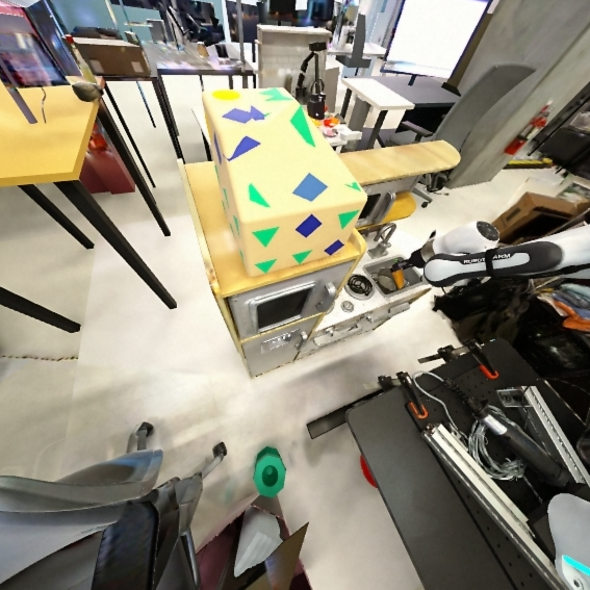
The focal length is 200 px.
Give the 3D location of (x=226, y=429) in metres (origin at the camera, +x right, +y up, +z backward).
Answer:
(-0.375, -0.691, -1.031)

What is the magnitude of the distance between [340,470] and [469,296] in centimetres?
136.5

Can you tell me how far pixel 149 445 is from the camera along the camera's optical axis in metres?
0.943

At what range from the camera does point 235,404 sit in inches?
42.97

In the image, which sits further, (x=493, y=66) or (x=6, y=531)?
(x=493, y=66)

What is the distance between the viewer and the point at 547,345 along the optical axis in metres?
1.258

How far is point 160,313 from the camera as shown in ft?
4.138

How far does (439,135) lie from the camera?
1.616 meters

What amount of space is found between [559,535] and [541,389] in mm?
354

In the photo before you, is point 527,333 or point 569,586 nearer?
point 569,586

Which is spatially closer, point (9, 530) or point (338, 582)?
point (9, 530)

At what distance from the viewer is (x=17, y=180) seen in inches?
18.33

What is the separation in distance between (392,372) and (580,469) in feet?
2.717

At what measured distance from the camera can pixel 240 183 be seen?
0.209 m

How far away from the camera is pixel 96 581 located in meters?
0.293

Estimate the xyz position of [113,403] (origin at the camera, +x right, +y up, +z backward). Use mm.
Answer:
(-976, -567, -995)

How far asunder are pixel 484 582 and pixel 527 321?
1.391 meters
